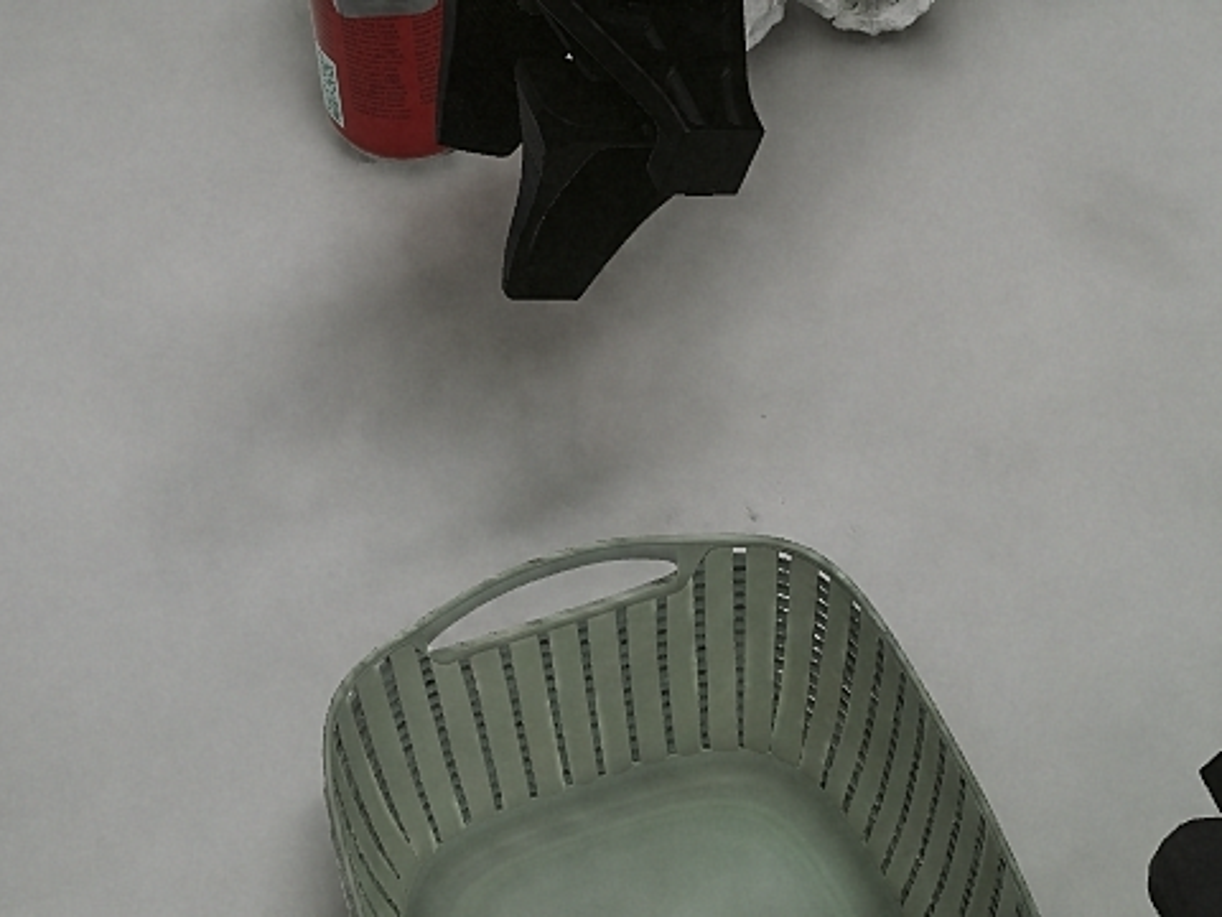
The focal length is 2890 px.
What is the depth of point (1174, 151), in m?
0.936
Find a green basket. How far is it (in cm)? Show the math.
Position in the image: (632, 854)
Edges: (325, 724), (946, 724)
Span in pixels = 946 - 325 = 621 px
Actual span ≈ 15.7 cm
Depth = focal length * actual span / span in pixels = 2890 * 15.7 / 621 = 73.1 cm
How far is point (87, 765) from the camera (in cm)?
83.8
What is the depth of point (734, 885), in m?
0.793
